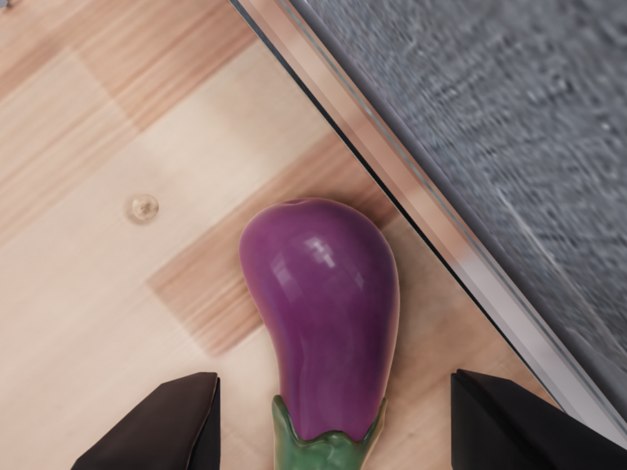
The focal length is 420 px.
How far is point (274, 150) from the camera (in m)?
0.115
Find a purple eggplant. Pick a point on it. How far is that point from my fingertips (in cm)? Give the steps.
Where the fingertips would meet: at (337, 419), depth ≈ 9.5 cm
Purple eggplant: at (309, 256), depth ≈ 9.0 cm
Ahead = object depth - fingertip depth = 9.0 - 9.5 = -0.5 cm
Right of the fingertips ≈ -0.6 cm
Down from the fingertips ≈ -3.7 cm
Straight-line distance = sqrt(ahead^2 + right^2 + down^2) = sqrt((-0.5)^2 + (-0.6)^2 + (-3.7)^2) = 3.8 cm
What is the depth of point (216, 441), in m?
0.085
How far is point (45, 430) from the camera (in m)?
0.116
